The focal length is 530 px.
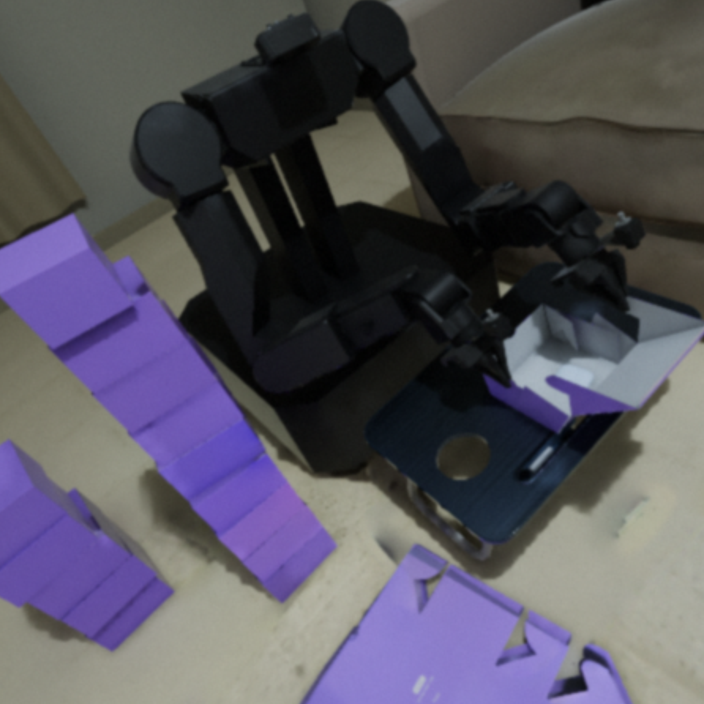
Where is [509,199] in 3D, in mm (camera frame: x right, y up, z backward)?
(232, 219, -752)

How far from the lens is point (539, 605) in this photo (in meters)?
0.794

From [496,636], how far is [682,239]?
0.767 m

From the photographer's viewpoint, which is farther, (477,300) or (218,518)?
(477,300)

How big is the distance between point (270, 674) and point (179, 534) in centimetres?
39.1

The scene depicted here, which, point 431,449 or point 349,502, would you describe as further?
point 349,502

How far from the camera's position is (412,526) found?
3.178ft

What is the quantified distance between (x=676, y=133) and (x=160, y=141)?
781 millimetres

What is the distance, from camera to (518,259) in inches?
51.14

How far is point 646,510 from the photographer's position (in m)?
0.843

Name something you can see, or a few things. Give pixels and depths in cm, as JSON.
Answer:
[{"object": "purple carton", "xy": [239, 494], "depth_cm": 80.3}, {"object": "dark lap desk", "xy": [423, 428], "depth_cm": 89.1}]

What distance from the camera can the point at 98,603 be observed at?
0.925 meters

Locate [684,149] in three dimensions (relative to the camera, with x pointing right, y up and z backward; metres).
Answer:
(0.531, 0.320, -0.804)

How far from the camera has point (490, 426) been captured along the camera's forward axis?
840 millimetres

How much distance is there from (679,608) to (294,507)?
60.4cm

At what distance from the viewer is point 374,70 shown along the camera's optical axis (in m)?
0.912

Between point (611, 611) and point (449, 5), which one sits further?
point (449, 5)

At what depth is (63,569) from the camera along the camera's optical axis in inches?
34.10
